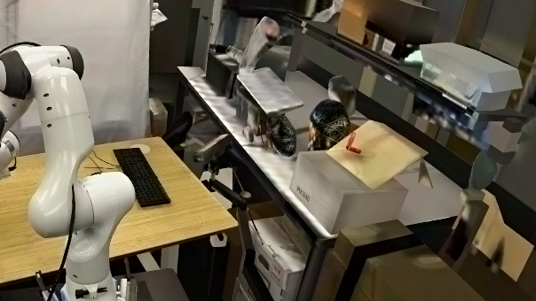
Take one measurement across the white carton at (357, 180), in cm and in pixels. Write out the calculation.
Real size ≈ 47.1 cm
Endpoints: (303, 205), (424, 150)
Size in the image = √((424 - 303)² + (205 - 150)²) = 133 px
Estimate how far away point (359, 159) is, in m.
1.576
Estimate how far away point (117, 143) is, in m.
2.058
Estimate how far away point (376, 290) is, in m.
1.349
